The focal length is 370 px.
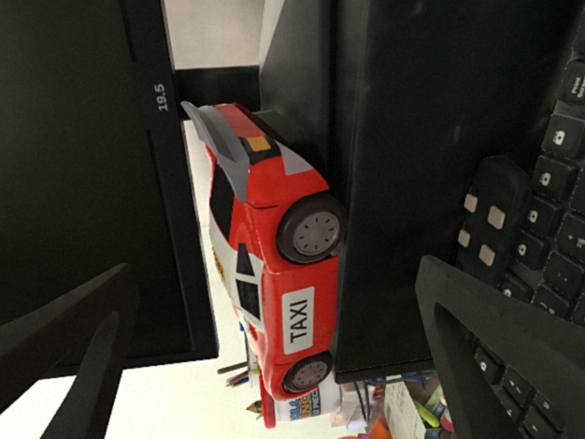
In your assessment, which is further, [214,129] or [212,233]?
[212,233]

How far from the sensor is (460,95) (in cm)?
17.3

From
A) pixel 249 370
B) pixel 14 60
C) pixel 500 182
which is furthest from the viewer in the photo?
pixel 249 370

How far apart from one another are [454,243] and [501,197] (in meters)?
0.05

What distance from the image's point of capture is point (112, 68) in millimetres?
230

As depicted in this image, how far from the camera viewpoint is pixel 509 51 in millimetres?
165

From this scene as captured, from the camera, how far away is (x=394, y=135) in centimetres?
17.8

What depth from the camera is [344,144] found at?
196 millimetres

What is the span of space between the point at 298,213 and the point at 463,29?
0.11 metres

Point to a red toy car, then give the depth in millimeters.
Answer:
(265,241), 188 millimeters

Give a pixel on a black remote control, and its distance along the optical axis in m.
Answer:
[508, 204], 0.178 m

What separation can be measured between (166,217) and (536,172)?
9.10 inches

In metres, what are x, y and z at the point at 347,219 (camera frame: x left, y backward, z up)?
(-0.030, -0.203, 0.000)

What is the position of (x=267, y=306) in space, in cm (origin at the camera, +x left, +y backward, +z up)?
(1.5, -23.0, -5.3)

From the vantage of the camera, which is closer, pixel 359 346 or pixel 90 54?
pixel 90 54

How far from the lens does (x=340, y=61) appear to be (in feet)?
0.62

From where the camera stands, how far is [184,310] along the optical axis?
315mm

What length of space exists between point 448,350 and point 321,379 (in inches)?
7.74

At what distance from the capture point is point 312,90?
20.7 cm
